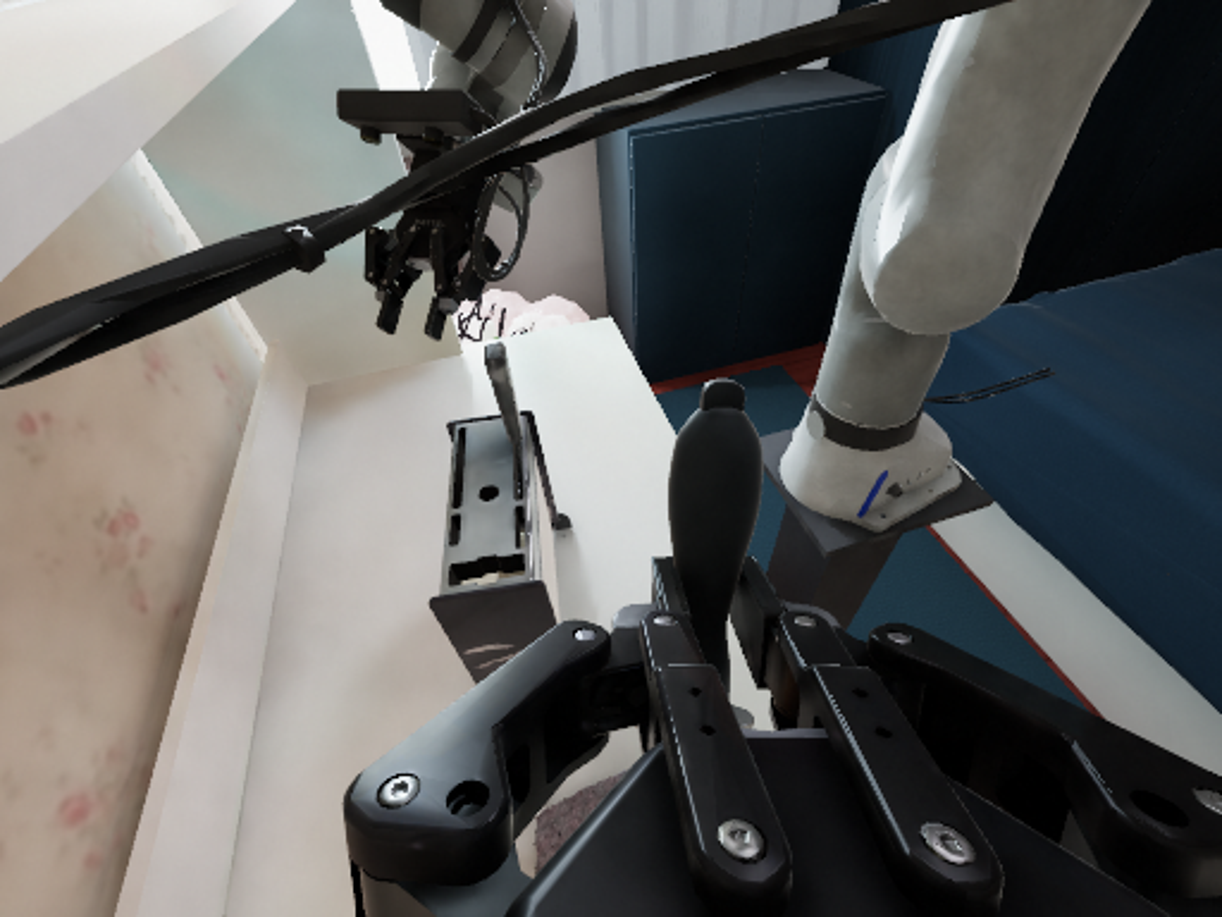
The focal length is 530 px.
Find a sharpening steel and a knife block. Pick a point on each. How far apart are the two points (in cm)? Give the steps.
Sharpening steel: at (702, 462), depth ≈ 13.7 cm
Knife block: at (485, 507), depth ≈ 45.7 cm
Gap across the image ≈ 13.8 cm
Depth gap = 45.7 - 13.7 = 32.0 cm
Straight-line distance = sqrt(gap across the image^2 + depth gap^2) = sqrt(13.8^2 + 32.0^2) = 34.8 cm
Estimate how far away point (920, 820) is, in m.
0.067
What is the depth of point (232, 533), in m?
0.595
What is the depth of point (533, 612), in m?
0.427
